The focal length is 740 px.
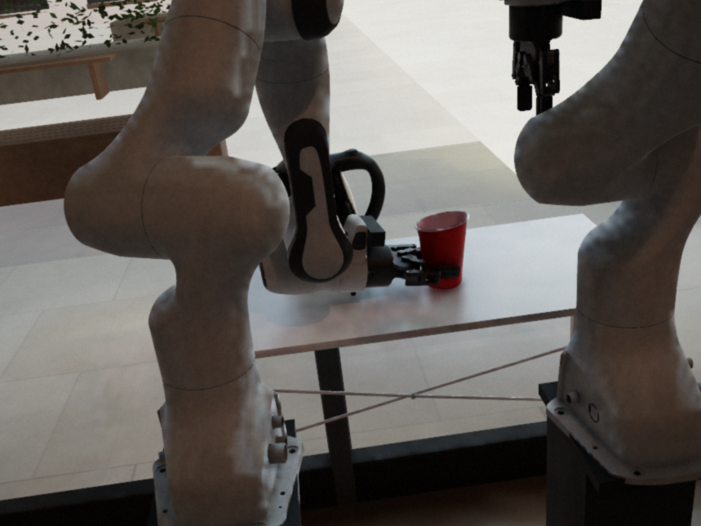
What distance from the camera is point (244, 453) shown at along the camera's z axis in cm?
80.5

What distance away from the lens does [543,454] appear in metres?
1.902

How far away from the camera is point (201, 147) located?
32.81 inches

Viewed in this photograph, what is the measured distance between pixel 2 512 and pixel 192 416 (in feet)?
4.230

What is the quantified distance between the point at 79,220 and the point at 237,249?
7.21 inches

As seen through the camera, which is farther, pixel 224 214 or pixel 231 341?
pixel 231 341

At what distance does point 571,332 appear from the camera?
166.9 cm

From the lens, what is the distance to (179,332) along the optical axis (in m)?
0.788

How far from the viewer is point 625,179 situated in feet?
2.513

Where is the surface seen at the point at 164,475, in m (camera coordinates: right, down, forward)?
(-0.225, 0.257, 0.892)

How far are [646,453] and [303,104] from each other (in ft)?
2.060

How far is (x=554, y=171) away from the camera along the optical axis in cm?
76.6

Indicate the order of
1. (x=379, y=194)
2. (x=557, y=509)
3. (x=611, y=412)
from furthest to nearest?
(x=379, y=194) > (x=557, y=509) > (x=611, y=412)

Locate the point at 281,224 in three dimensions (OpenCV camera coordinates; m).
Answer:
(-0.068, -0.039, 0.743)

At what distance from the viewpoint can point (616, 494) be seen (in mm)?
913

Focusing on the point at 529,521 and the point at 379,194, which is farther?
the point at 529,521

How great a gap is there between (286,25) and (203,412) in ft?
1.541

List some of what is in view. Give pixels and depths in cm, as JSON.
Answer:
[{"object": "red cup", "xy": [445, 246], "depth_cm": 127.5}]
